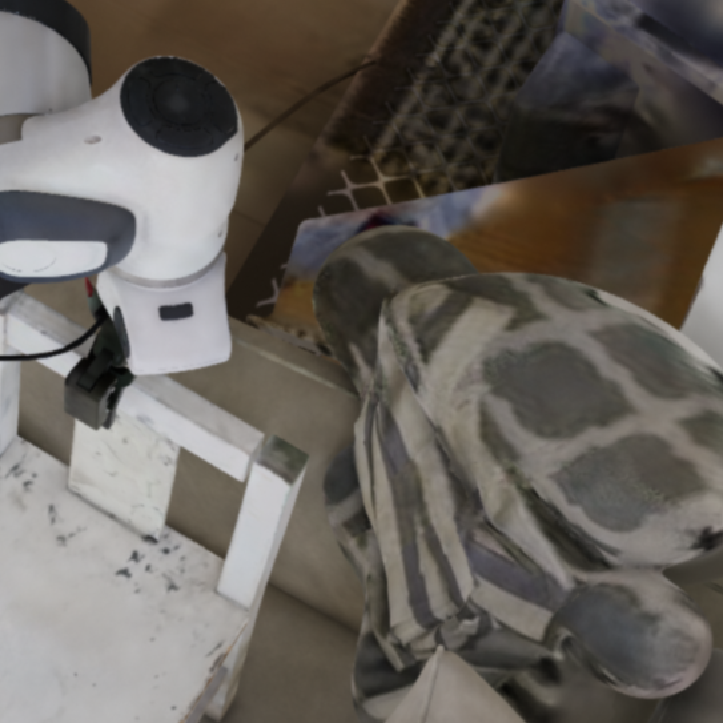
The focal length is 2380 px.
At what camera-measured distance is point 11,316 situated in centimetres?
166.0

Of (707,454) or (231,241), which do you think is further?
(231,241)

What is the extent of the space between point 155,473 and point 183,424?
12.0 centimetres

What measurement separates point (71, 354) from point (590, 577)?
0.42 metres

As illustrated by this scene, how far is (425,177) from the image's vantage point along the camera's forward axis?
9.297 ft

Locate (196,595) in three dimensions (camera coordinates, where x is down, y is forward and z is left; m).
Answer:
(0.181, 1.838, 0.128)

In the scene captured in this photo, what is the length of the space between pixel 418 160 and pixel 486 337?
39.49 inches

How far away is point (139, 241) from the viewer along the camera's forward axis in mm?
1417

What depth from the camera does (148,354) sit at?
1.46m

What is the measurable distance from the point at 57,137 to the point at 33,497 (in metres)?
0.55

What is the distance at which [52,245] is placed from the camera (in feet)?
4.52

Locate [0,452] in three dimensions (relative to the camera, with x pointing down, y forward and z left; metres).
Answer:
(0.071, 1.860, 0.282)

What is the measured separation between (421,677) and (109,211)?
515 millimetres

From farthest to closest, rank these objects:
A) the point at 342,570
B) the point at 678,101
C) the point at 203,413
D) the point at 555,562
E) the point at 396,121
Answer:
the point at 396,121
the point at 678,101
the point at 342,570
the point at 555,562
the point at 203,413

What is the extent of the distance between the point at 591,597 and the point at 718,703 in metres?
0.14

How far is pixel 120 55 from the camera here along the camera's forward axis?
2.89m

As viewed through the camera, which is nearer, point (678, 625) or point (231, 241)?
point (678, 625)

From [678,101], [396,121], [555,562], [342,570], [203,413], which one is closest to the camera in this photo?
[203,413]

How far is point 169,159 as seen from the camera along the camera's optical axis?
4.428 feet

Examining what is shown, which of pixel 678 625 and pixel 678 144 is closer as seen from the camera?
pixel 678 625

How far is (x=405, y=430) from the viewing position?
189.2 centimetres

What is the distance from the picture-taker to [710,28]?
8.492ft

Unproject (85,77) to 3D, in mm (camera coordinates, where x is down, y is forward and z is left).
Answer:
(-170, 1430, 166)
